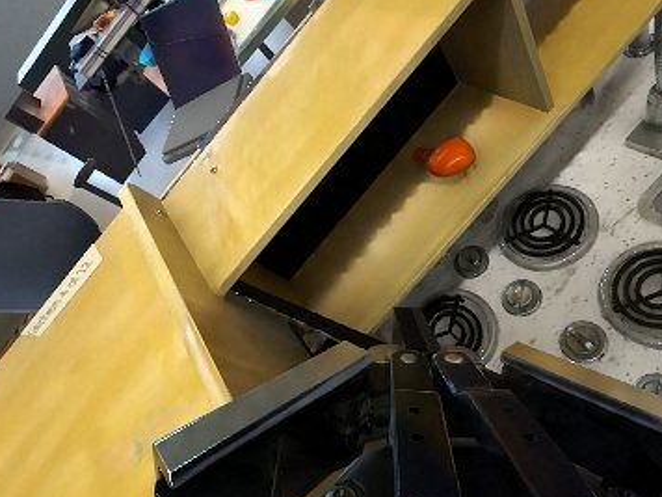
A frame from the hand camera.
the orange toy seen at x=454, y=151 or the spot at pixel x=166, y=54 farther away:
the spot at pixel x=166, y=54
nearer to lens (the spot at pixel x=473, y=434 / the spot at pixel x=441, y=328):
the spot at pixel x=473, y=434
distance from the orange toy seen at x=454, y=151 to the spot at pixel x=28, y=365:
434 mm
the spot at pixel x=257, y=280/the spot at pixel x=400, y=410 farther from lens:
the spot at pixel x=257, y=280
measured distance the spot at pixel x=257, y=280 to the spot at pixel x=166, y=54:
959 mm
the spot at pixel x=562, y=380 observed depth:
108 mm
